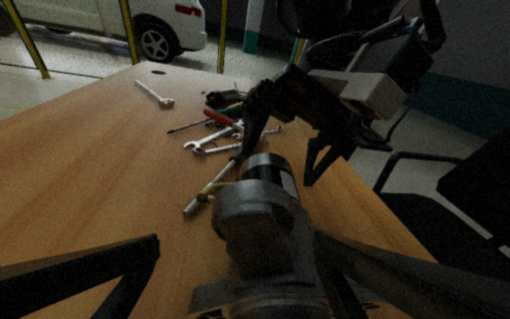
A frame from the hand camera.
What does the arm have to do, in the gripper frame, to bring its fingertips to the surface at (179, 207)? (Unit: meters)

Left: 0.080 meters, then down: 0.029 meters, then forward: 0.112 meters

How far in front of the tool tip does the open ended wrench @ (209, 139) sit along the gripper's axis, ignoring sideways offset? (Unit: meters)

Approximately 0.242 meters

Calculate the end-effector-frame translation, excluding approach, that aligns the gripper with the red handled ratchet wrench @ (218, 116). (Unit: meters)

Left: 0.066 meters, then up: 0.100 meters

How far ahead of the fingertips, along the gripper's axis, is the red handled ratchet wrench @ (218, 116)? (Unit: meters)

Approximately 0.274 meters

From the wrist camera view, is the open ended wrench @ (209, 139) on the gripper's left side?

Yes

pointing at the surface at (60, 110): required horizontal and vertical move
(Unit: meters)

Left: 0.352 meters, then up: 0.106 meters

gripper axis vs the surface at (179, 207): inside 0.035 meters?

No

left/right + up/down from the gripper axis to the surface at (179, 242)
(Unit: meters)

Left: 0.067 meters, then down: 0.052 meters

